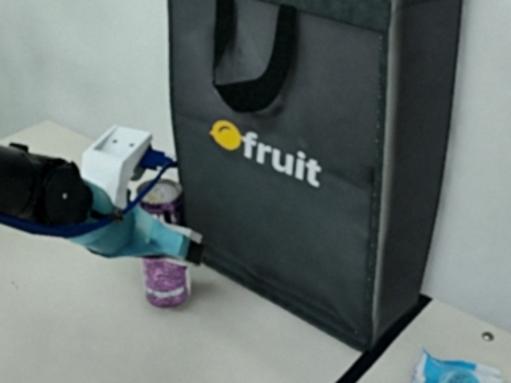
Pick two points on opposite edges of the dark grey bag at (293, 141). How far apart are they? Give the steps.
Actual span ~ 31.6 cm
Endpoints: (171, 127), (446, 159)
Span in pixels = sqrt((446 - 171)**2 + (159 - 127)**2) = 277 px
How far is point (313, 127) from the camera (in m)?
0.665
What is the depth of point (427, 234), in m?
0.758
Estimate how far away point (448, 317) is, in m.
0.798
